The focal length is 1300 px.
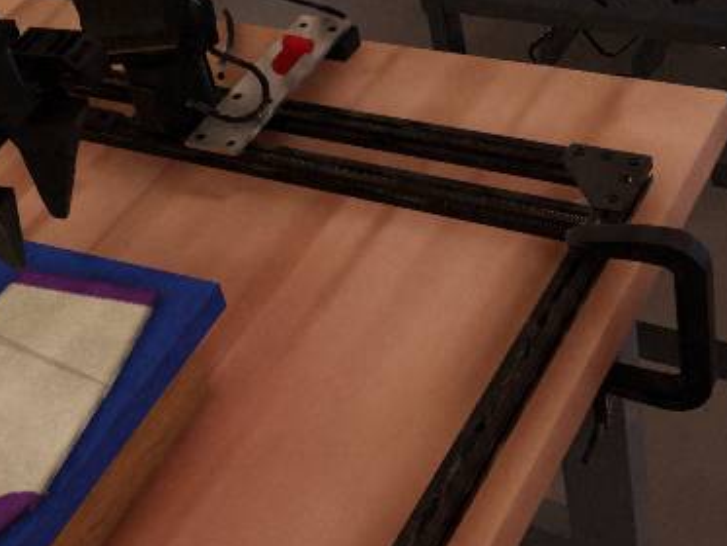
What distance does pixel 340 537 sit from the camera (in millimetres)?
737

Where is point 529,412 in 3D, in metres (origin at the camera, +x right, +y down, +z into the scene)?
(0.098, 0.083, 0.778)

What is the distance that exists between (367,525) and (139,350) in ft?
0.545

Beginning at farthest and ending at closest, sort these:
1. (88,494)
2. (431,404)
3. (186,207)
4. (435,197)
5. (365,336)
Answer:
(186,207), (435,197), (365,336), (431,404), (88,494)

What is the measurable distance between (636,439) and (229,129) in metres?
0.475

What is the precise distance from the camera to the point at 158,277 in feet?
2.632

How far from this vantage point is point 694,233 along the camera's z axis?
209.2 cm

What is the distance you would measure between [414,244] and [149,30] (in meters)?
0.250

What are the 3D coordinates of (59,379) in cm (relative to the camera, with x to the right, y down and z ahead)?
(-17.6, 6.1, 74.5)

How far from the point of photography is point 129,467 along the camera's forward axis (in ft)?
2.539

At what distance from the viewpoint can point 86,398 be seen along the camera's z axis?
72.9cm

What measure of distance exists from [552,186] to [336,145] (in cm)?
18.2

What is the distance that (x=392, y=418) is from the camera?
794 mm

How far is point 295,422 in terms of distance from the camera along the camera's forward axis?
31.77 inches

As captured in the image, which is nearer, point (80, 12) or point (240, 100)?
point (80, 12)

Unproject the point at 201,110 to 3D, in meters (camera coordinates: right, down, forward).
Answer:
(-0.127, -0.128, 1.011)

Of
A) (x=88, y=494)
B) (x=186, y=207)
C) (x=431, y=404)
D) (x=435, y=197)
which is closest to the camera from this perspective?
(x=88, y=494)

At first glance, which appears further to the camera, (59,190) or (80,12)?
(80,12)

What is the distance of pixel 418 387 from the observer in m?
0.809

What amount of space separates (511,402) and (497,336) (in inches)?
3.03

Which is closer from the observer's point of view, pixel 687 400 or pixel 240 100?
pixel 687 400

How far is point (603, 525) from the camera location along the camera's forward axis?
1.276 metres

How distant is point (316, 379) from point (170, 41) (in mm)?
292
